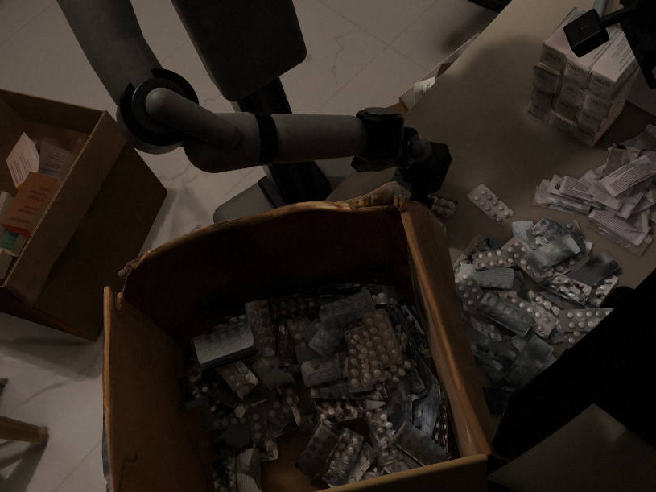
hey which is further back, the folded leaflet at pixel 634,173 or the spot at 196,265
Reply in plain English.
The folded leaflet at pixel 634,173 lies farther out.
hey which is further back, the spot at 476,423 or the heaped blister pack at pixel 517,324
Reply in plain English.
The heaped blister pack at pixel 517,324 lies farther out.
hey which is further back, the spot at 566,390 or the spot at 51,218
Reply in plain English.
The spot at 51,218 lies farther out.
